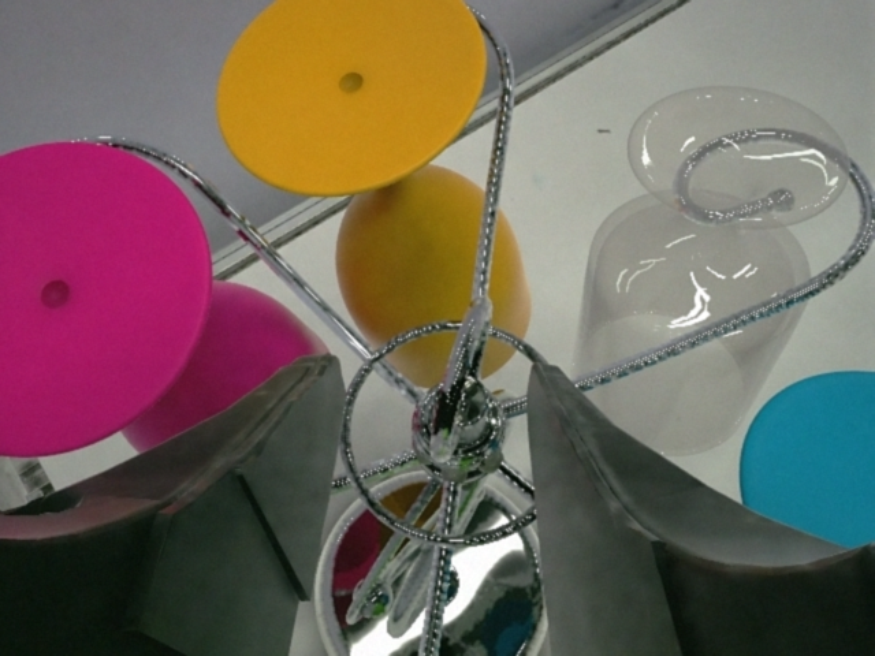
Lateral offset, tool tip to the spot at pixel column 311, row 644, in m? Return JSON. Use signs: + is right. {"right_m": -0.08}
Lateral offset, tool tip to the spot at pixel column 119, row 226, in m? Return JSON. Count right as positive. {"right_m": -0.08}
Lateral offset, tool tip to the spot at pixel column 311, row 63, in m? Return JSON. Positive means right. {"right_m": -0.04}
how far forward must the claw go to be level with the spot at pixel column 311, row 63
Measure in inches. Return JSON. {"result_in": 4}
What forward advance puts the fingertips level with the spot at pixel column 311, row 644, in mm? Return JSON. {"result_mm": 16}
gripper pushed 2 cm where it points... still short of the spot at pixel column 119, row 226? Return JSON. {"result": true}
